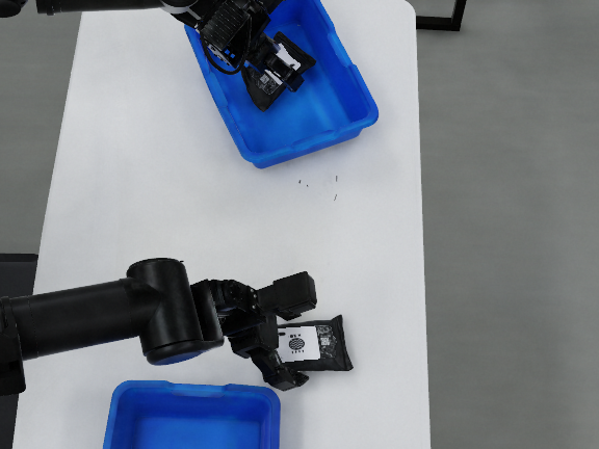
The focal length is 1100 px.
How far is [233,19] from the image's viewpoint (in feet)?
5.33

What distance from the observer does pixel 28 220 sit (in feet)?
8.58

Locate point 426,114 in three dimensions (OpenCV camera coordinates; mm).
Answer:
(324, -279, 2789)

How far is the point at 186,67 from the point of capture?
1915mm

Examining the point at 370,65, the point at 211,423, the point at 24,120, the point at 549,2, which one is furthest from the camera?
the point at 549,2

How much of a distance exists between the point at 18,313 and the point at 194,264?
47.0 cm

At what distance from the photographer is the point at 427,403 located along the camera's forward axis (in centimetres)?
163.3

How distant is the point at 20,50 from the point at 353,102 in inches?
51.99

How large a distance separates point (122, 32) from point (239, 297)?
0.71 meters

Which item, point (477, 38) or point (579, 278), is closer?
point (579, 278)

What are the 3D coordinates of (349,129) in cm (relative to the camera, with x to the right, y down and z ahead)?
(8.1, -15.3, 176.7)

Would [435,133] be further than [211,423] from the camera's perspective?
Yes

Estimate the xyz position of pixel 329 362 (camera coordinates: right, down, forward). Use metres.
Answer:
(0.044, 0.205, 1.630)

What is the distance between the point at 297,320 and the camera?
5.548 feet

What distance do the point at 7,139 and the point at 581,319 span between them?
145.4 centimetres

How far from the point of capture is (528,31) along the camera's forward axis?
9.593 ft

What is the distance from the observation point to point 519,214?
2657mm

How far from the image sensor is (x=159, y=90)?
189.0cm

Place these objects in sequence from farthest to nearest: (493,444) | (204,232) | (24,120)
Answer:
(24,120), (493,444), (204,232)

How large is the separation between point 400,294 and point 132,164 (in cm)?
49.3

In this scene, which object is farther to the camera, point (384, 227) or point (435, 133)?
point (435, 133)

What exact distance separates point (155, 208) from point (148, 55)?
309 mm

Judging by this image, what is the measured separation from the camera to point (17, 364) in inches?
50.55
